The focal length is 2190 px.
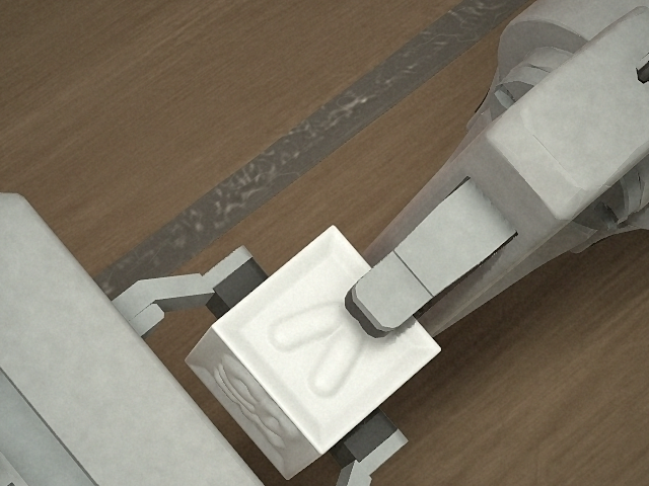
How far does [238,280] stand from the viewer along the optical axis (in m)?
0.673

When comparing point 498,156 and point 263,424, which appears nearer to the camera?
point 498,156

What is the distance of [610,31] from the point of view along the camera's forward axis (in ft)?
2.080

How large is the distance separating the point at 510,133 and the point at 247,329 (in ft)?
0.336

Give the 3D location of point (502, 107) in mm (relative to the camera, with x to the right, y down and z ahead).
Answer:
(59, -45, 732)

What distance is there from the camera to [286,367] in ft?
2.150

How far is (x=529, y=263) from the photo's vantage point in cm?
79.5

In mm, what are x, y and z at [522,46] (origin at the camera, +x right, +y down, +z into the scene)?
(66, -66, 731)

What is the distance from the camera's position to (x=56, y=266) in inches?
25.62

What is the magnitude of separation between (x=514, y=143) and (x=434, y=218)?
0.129 feet

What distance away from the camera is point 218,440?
649 millimetres

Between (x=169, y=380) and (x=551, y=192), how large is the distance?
0.128 metres

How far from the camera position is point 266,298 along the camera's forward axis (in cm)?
65.8

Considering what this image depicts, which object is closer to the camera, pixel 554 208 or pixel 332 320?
pixel 554 208

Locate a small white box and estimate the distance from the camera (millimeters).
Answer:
(299,371), 656 millimeters

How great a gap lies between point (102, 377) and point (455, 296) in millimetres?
126

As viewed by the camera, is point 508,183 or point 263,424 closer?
point 508,183

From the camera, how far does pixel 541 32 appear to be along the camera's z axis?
716mm
